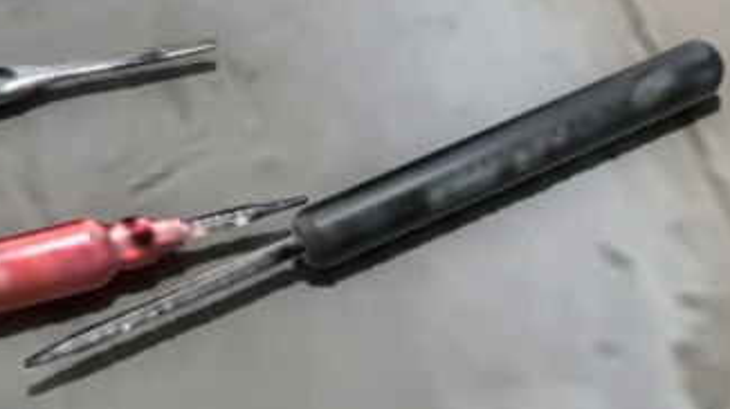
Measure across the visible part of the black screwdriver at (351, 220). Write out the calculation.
True span ~ 11.6 cm
Edge pixels: (23, 363), (723, 60)
Span in the image = sqrt((723 - 23)**2 + (363 - 60)**2) = 763 px
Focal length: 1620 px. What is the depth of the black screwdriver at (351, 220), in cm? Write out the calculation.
Depth = focal length * true span / span in the image = 1620 * 11.6 / 763 = 24.6 cm
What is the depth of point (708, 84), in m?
0.255
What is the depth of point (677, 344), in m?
0.233
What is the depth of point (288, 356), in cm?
23.2
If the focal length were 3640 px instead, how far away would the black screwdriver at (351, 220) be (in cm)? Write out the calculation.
Depth = focal length * true span / span in the image = 3640 * 11.6 / 763 = 55.3 cm
